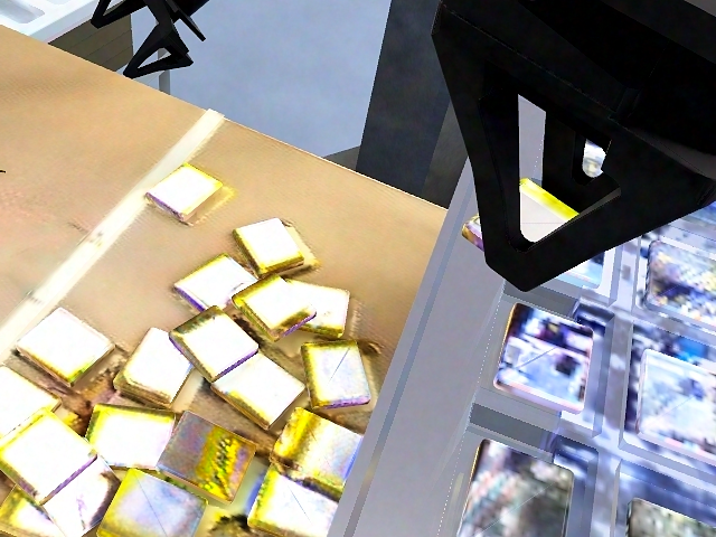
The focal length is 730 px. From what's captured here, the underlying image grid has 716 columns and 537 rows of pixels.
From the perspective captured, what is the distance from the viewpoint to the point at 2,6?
1061 mm

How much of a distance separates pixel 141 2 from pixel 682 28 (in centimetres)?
92.7

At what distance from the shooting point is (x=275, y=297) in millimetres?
341

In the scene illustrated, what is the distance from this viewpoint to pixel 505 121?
0.17m

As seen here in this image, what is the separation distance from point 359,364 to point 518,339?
0.391 feet

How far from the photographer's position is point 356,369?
1.075 ft

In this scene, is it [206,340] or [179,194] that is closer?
[206,340]

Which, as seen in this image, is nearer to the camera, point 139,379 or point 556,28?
point 556,28

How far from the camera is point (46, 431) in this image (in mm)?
278

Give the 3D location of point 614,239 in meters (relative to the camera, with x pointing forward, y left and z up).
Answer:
(0.159, -0.056, 0.006)

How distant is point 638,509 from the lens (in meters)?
0.19

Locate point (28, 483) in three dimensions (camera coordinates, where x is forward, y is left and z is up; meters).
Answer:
(0.263, 0.118, -0.077)

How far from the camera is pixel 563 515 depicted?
0.615ft

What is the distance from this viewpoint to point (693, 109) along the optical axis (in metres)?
0.13

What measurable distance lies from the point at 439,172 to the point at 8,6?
0.69m

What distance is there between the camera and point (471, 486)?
190 millimetres

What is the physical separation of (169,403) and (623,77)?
23.1 centimetres

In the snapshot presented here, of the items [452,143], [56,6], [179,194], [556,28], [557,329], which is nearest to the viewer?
[556,28]

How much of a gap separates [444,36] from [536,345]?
108 millimetres

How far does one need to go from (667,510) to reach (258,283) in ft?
0.68

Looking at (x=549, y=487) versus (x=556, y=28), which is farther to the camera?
(x=549, y=487)

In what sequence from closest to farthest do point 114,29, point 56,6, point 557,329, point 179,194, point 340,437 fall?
point 557,329
point 340,437
point 179,194
point 56,6
point 114,29

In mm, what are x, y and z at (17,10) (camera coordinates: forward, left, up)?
(1059, 493, 373)
